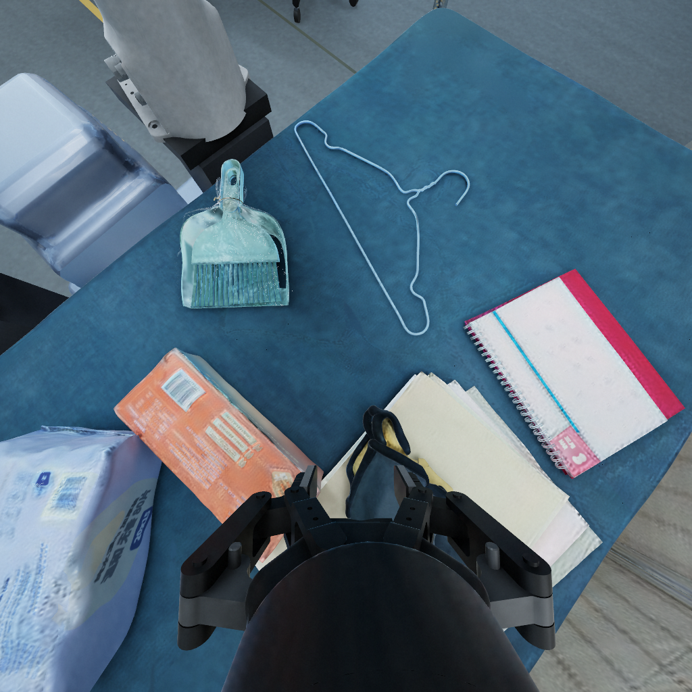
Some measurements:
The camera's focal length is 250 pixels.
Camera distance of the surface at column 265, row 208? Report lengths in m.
0.379 m
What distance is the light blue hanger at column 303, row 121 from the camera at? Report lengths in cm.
40.7 cm
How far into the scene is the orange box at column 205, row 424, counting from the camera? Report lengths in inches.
10.4 in
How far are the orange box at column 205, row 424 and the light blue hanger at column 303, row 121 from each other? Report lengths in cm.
47.9 cm
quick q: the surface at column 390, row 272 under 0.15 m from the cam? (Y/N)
N
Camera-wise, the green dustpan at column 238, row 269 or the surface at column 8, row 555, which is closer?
The surface at column 8, row 555
